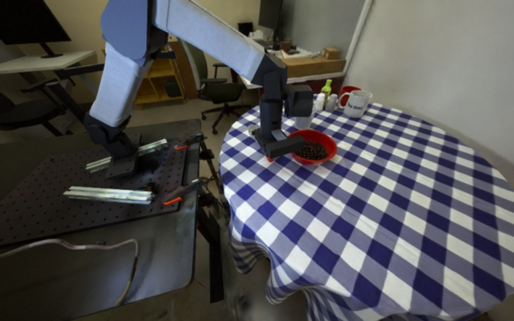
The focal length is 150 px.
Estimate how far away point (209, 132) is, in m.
1.948
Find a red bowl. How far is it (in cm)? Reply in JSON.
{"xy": [321, 136], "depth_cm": 54.5}
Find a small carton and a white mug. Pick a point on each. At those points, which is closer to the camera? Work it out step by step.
Small carton: at (329, 51), depth ≈ 112.3 cm
White mug: at (361, 102), depth ≈ 65.6 cm
Comparison: 65.6 < 112.3
Closer to the camera: white mug
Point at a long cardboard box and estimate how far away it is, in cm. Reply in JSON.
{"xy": [313, 63], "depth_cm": 109.0}
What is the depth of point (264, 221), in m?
0.385
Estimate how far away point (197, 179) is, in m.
0.397
